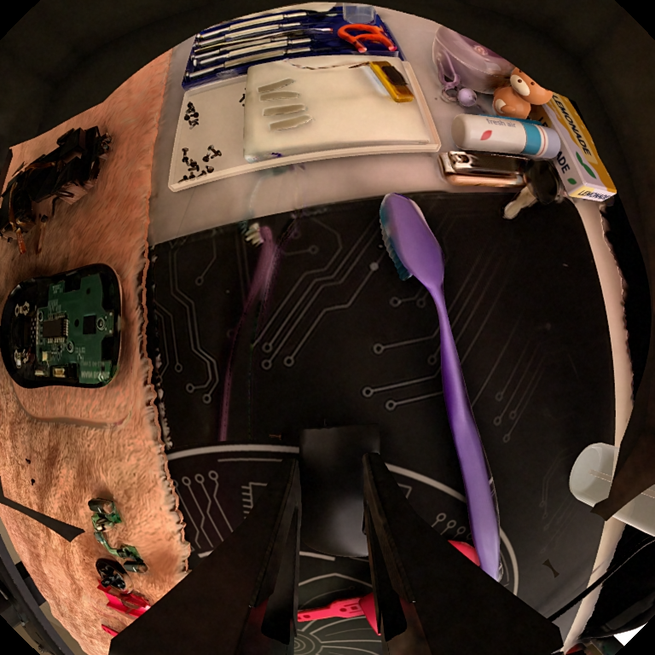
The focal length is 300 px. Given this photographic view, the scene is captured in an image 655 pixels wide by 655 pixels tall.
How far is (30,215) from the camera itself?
0.10 meters

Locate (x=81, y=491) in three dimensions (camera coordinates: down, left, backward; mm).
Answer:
(84, 126, -101)

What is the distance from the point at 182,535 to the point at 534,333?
0.18m

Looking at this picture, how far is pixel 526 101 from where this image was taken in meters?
0.10

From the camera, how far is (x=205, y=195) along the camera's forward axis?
11.6 cm

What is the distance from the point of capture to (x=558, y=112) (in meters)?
0.10

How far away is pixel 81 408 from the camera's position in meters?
0.11

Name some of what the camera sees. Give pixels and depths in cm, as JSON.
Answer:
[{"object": "purple toothbrush", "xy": [399, 228], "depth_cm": 9.2}, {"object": "nail clipper", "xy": [467, 171], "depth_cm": 10.9}]

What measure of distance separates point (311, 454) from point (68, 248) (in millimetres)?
159

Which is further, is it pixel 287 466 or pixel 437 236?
pixel 437 236

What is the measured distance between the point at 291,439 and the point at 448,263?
9.0 centimetres

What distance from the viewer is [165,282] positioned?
111 millimetres

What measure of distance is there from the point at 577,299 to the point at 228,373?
6.23 inches

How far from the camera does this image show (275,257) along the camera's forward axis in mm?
111

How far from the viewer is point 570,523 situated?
97mm

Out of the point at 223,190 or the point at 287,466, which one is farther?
the point at 223,190

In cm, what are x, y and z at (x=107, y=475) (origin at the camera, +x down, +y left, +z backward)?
(6.8, 10.2, -10.1)

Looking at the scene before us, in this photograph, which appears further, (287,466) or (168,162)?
(168,162)
